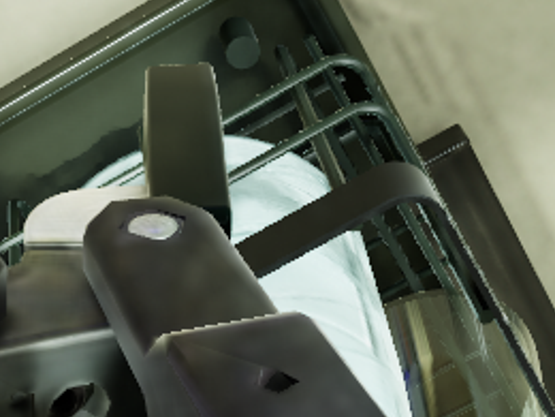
range to the spot at pixel <261, 311>	111mm
farther from viewpoint the spot at pixel <101, 227> vs the spot at pixel <11, 88>	The spot at pixel <11, 88>
spatial distance the spot at pixel <297, 159> to the spot at pixel <327, 84>	21mm
distance from the spot at pixel <11, 88> to the spot at pixel <62, 107>	16mm
the spot at pixel <327, 84> depth value	381mm
depth reading for the spot at pixel <214, 274>	115mm
camera-to-spot at pixel <62, 107> distance	386mm
distance between the spot at pixel <261, 311> and the spot at pixel <214, 274>	6mm
